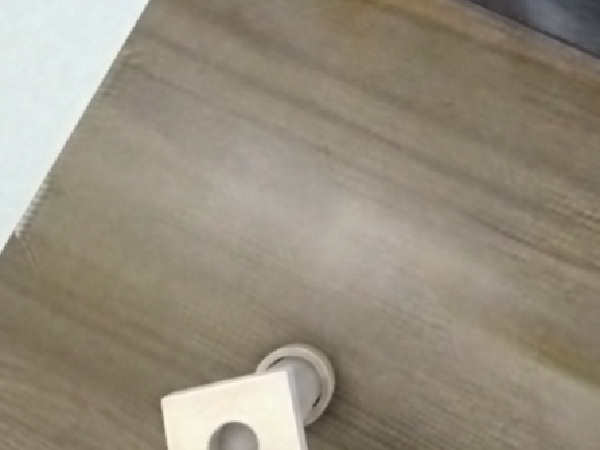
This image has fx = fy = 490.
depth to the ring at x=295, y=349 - 27 cm
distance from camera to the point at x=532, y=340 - 25 cm
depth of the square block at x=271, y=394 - 18 cm
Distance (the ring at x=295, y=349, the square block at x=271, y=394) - 9 cm
